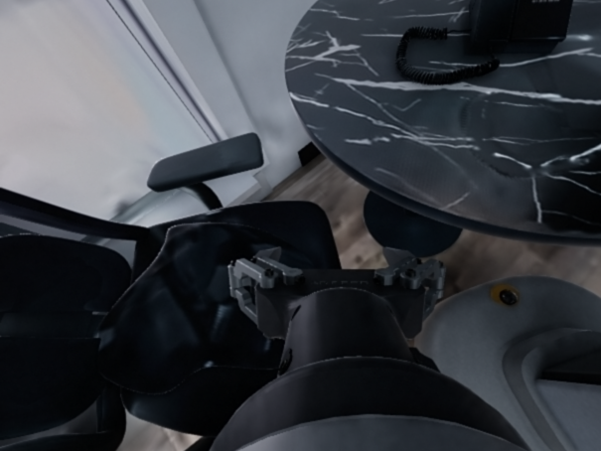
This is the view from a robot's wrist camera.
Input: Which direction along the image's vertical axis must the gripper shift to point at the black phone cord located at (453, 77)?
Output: up
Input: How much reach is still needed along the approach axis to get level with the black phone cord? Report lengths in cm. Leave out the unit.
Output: 15.7
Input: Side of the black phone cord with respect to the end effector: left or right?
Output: right
